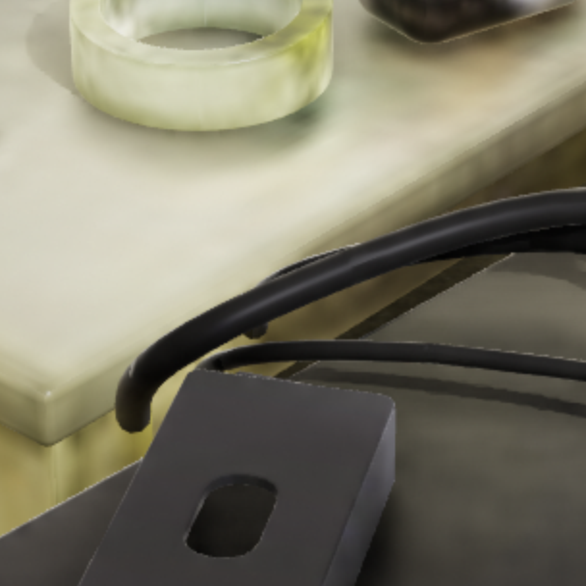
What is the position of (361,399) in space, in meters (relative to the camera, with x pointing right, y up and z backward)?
(0.010, -0.015, -0.422)

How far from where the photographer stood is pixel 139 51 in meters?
1.153

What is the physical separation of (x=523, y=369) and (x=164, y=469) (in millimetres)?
63

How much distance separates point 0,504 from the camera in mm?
1084

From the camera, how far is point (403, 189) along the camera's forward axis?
3.686ft

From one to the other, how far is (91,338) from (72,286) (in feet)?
0.119

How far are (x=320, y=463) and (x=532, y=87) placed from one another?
0.795 metres

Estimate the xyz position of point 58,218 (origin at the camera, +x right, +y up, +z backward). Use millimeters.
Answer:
(-87, 28, -1101)

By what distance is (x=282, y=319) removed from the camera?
1.152 meters

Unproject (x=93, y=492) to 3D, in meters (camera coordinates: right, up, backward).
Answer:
(-0.029, -0.029, -0.429)

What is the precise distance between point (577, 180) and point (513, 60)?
9.4 cm

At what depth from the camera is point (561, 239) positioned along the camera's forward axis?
1.551 ft

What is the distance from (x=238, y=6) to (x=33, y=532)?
0.823 metres

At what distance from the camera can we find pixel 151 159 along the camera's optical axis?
1140 millimetres

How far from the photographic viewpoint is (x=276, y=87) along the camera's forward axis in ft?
3.803

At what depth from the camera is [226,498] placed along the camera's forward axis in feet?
1.404

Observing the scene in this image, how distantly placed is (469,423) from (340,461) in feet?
0.136

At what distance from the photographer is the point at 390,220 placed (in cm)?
112.2
